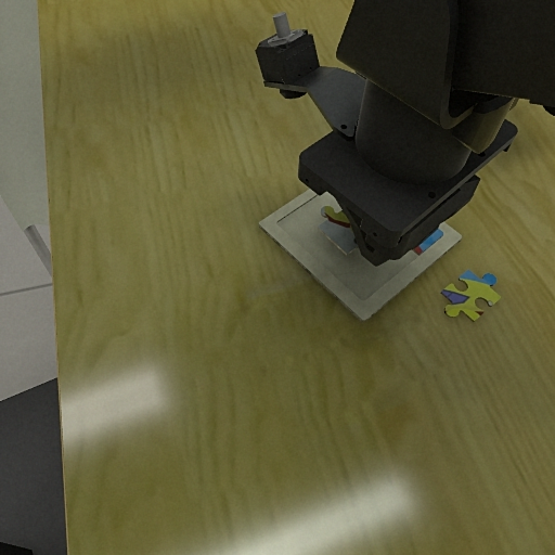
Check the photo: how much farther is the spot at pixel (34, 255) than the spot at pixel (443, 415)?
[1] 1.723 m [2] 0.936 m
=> 2
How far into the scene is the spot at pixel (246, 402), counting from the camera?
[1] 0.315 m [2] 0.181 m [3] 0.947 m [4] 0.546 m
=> 1
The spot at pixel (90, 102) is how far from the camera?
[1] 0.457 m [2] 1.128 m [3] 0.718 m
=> 1
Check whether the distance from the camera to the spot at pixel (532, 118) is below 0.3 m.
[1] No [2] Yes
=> 1
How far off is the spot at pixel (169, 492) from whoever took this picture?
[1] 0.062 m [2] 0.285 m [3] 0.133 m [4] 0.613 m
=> 2
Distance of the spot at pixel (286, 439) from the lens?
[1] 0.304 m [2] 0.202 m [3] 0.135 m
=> 1
